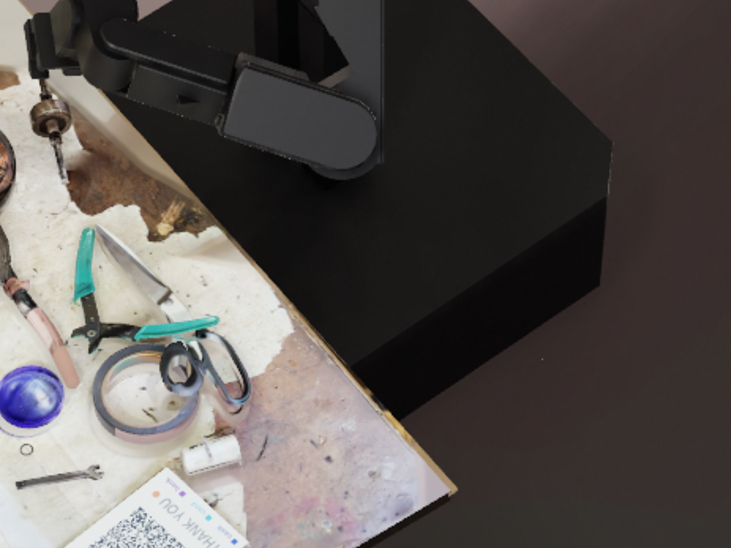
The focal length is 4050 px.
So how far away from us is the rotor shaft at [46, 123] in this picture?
459 cm
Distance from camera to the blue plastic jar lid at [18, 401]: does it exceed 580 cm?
no
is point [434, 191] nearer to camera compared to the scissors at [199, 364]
no
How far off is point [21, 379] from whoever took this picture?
442 cm
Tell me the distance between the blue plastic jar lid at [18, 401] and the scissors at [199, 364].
20 cm
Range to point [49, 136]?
457 cm
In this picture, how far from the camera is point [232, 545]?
430 cm
